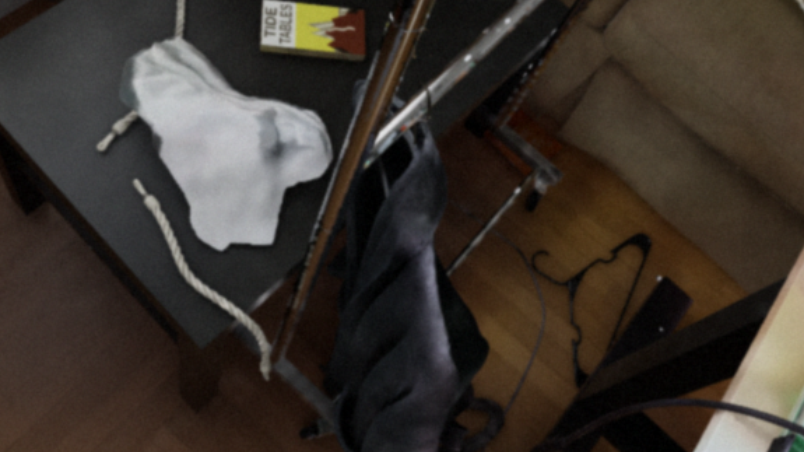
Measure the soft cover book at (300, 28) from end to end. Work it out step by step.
Actual size ≈ 16.8 cm
Edge pixels: (261, 25), (364, 35)
Size in the image = √((364 − 261)² + (35 − 25)²) = 103 px
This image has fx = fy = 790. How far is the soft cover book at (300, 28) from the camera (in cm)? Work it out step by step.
Distance from the camera = focal length × actual size ÷ size in the image = 790 × 16.8 ÷ 103 = 128.9 cm
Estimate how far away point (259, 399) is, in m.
1.461
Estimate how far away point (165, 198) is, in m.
1.122
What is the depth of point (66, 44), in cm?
119.8
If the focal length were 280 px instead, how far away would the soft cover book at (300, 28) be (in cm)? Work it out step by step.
Distance from the camera = focal length × actual size ÷ size in the image = 280 × 16.8 ÷ 103 = 45.7 cm
